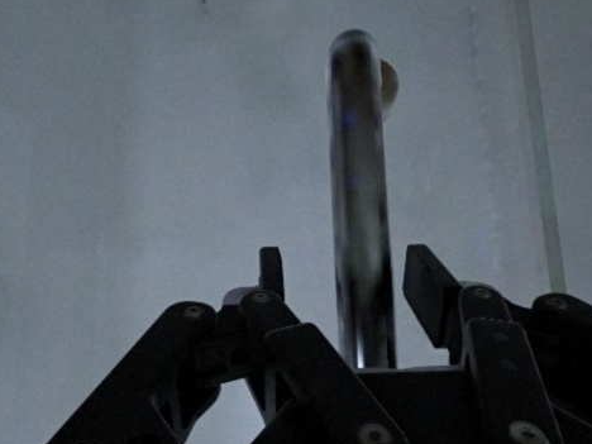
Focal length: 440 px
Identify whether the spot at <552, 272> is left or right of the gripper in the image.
right
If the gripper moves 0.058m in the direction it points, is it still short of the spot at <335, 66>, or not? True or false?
False
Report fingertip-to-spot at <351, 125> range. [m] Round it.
0.05
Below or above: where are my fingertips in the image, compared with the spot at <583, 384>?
Above
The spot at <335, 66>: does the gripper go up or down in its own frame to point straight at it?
up
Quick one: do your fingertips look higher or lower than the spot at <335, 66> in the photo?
Lower
